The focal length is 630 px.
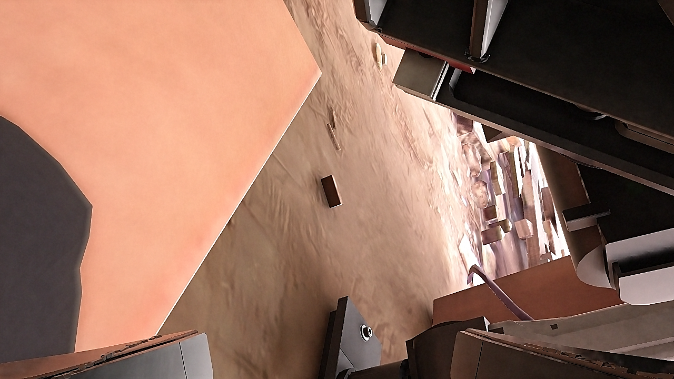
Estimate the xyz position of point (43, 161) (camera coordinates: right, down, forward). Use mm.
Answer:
(-71, -7, 151)

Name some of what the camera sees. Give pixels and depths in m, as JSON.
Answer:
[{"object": "little block", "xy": [333, 201], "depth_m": 0.686}]

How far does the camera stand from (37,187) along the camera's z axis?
0.480ft

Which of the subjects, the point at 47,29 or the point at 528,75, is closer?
the point at 528,75

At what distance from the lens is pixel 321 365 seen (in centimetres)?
55.2

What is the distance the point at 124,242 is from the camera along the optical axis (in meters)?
0.169

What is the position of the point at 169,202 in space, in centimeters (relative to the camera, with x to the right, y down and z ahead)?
(-5.1, 0.4, 19.2)

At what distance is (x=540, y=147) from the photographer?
28.2 centimetres

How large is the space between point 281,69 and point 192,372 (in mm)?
224

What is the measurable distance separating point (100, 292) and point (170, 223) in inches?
1.49

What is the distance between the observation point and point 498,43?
115 mm

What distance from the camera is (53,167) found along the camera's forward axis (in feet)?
0.502

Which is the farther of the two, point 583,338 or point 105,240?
point 583,338

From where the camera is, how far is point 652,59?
4.22 inches

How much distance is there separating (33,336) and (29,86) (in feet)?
0.210

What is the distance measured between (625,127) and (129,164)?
5.17 inches

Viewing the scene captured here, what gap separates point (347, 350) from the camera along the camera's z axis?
0.564 metres
